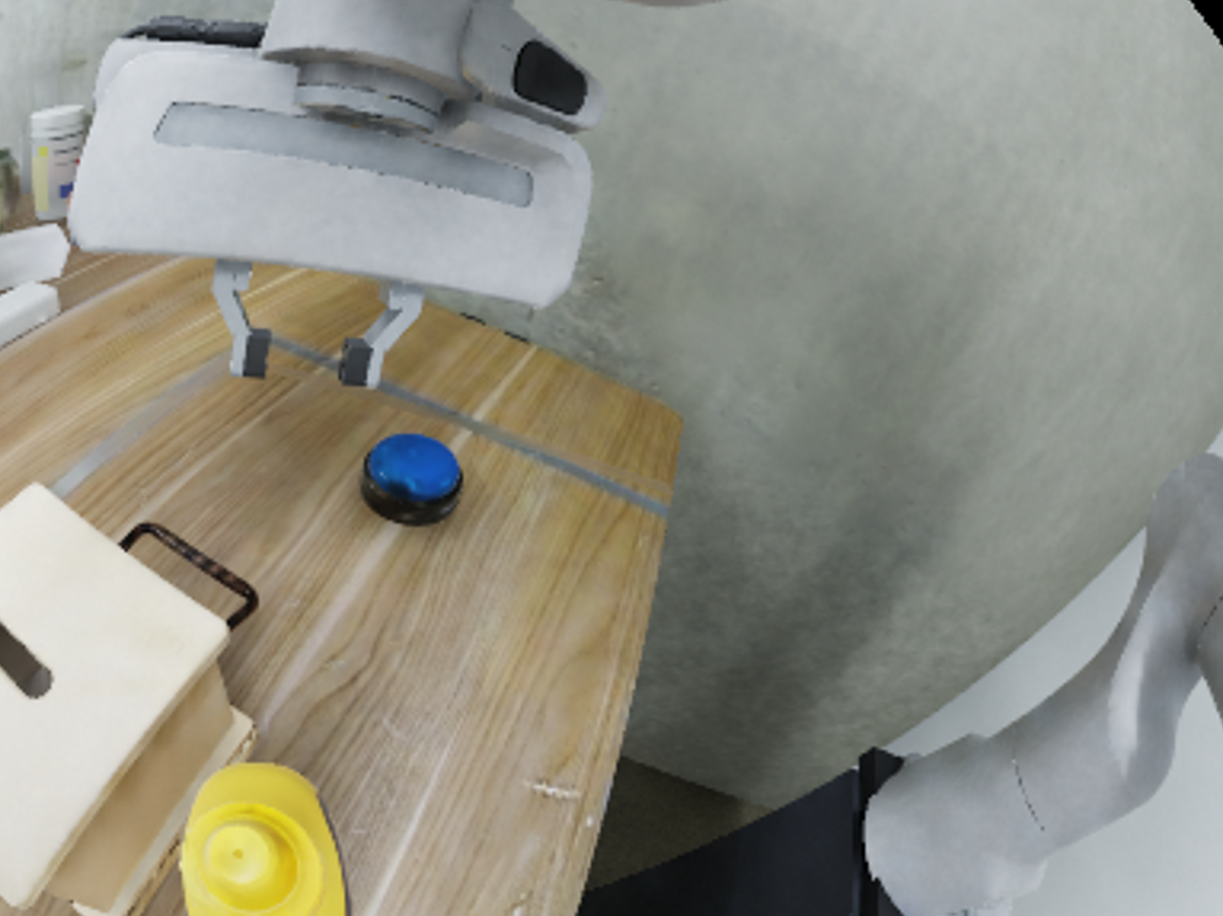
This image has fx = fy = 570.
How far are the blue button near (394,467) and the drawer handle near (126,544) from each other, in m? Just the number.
0.212
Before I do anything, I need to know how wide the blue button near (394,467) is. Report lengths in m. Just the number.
0.084
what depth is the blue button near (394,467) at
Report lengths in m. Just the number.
0.435
